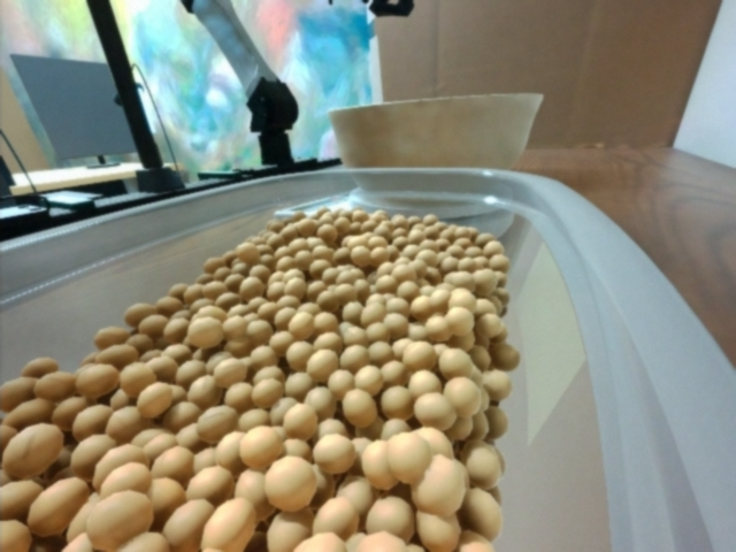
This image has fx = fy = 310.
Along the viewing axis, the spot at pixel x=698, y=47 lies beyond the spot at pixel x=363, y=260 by 58 cm.
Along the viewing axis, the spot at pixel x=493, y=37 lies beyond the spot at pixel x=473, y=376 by 78 cm.
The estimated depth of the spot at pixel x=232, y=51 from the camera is 59 cm.
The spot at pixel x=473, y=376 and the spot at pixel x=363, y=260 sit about 5 cm from each other.
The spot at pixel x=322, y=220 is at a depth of 12 cm.
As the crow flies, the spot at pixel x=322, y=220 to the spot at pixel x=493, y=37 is 103 cm.
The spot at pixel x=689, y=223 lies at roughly 27 cm from the camera.
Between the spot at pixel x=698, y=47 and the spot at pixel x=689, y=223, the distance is 75 cm.
